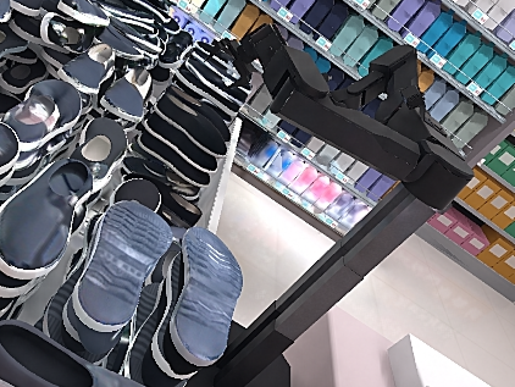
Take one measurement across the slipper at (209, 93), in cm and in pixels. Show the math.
Real size ~ 25.5 cm
Edges: (175, 70), (237, 112)
Size in the image = sqrt((237 - 175)**2 + (112 - 70)**2) = 75 px
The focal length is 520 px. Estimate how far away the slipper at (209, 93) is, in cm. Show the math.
Depth = focal length * real size / size in the image = 520 * 25.5 / 75 = 176.8 cm
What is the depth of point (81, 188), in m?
0.781
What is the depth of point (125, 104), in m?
1.252
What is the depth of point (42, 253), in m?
0.655
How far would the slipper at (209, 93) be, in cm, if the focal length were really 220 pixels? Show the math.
Depth = focal length * real size / size in the image = 220 * 25.5 / 75 = 74.8 cm
